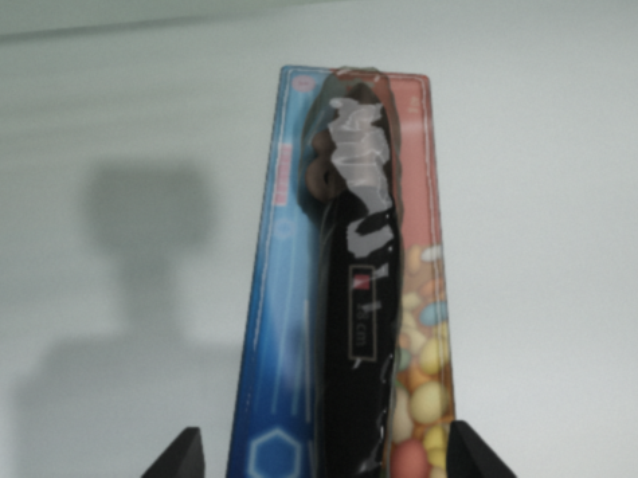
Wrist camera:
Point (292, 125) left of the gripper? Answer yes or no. Yes
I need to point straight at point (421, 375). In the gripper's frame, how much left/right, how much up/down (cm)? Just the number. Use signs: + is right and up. 3.4, -3.6
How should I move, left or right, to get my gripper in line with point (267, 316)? left
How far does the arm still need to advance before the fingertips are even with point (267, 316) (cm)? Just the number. 7.9
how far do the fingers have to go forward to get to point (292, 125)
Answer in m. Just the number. 0.160
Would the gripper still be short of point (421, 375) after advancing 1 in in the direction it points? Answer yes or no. Yes
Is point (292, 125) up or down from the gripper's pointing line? up
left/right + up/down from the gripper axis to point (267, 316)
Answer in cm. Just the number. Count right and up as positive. -2.1, -2.3
